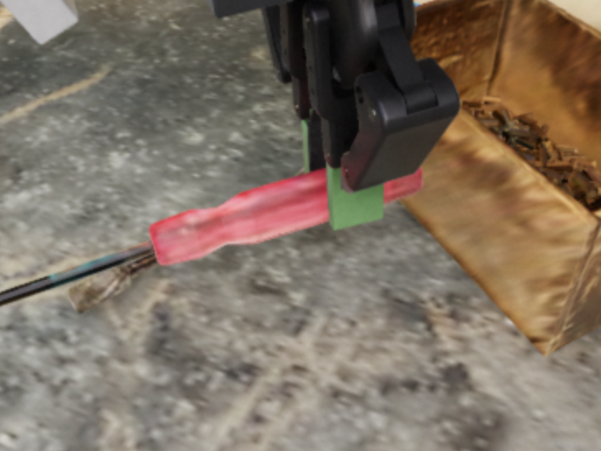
[request] Tell me how far into the scene the spot at pixel [274, 206] sits, measured from the camera. I need it in cm.
[reply] 32.1 cm
[request] does the camera sit more than 70 cm from the spot at pixel [432, 201]
Return a boolean.
[reply] false
[request] I'm trying to tell which is farther from the camera, the spot at pixel [595, 157] or the spot at pixel [509, 270].
[reply] the spot at pixel [595, 157]
[request] Is the spot at pixel [522, 208] or the spot at pixel [351, 89] the nearer one?
[reply] the spot at pixel [351, 89]
